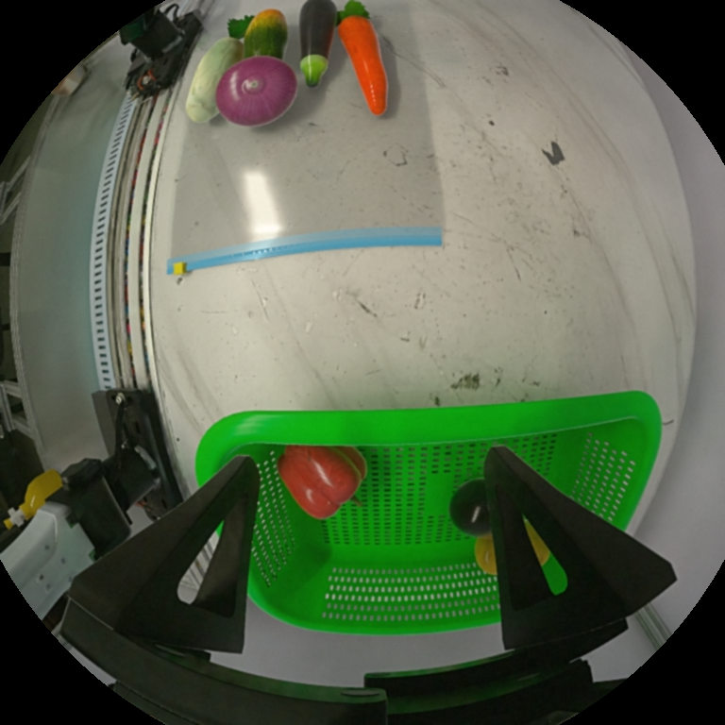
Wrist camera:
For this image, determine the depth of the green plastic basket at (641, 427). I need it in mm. 143
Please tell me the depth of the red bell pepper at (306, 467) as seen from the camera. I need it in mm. 205
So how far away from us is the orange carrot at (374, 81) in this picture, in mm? 163
